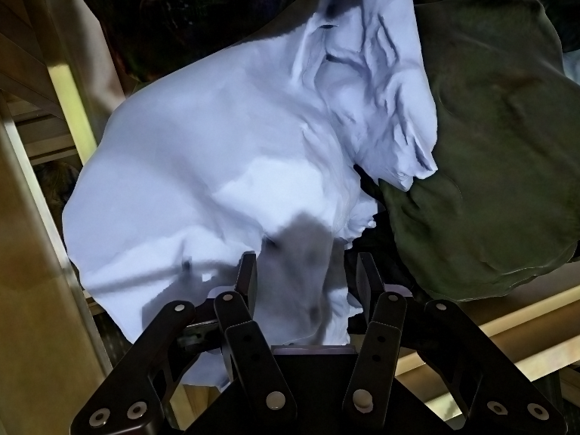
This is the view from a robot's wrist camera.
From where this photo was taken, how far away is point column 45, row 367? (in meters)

About 0.278 m

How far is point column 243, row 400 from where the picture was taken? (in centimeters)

About 10.3 cm

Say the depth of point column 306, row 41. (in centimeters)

About 25.0 cm

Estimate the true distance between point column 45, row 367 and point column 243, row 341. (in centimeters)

About 25.7 cm

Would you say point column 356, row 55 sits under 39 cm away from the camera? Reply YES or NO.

YES

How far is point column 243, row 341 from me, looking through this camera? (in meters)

About 0.116 m

